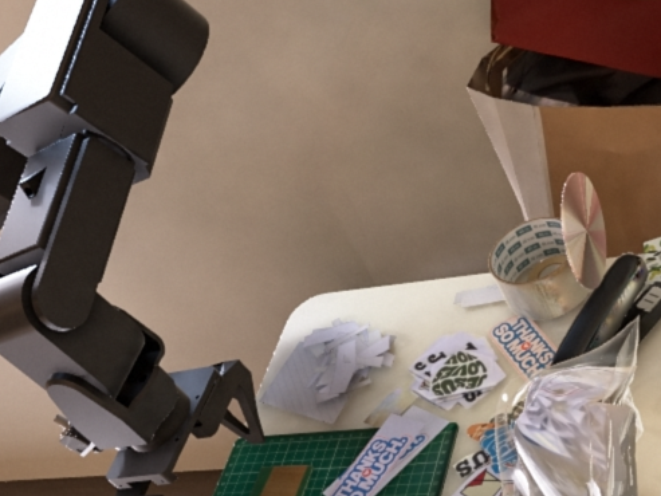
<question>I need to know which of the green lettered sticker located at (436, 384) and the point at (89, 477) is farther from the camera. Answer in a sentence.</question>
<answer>That's the point at (89, 477).</answer>
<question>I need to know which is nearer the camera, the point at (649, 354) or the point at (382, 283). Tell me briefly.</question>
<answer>Should be the point at (649, 354).</answer>
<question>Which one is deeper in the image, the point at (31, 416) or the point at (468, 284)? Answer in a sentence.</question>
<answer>The point at (31, 416) is more distant.</answer>
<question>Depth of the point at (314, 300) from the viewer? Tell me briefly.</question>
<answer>1.16 m from the camera.</answer>
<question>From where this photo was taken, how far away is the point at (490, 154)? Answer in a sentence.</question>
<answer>The point at (490, 154) sits about 1.46 m away.</answer>
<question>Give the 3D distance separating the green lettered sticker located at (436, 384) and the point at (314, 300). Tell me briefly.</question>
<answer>roughly 0.21 m</answer>
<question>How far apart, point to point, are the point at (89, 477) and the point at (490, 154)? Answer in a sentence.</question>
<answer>They're about 1.27 m apart.</answer>
